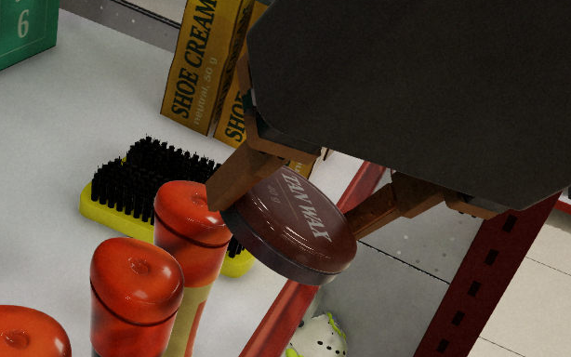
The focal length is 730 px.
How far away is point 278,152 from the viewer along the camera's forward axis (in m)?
0.246

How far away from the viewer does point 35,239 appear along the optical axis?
1.697 feet

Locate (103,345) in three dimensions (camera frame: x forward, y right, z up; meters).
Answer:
(0.321, -0.082, -0.075)

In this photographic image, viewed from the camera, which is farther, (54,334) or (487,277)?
(487,277)

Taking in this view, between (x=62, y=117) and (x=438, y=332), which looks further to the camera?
(x=438, y=332)

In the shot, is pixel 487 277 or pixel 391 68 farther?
pixel 487 277

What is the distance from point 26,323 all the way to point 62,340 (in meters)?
0.015

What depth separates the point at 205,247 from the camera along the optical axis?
0.368 meters

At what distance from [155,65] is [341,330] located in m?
0.444

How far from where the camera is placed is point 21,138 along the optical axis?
62.5 cm

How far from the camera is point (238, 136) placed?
0.698 m

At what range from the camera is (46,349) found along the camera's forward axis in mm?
267

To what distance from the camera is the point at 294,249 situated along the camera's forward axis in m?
0.288

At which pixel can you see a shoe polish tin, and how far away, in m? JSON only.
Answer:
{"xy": [266, 252], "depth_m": 0.291}

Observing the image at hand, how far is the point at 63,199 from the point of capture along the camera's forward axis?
567 millimetres

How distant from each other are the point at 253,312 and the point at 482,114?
1.024 ft

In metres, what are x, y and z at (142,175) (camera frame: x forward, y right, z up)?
(0.563, -0.111, 0.003)

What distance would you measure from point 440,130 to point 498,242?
665 mm
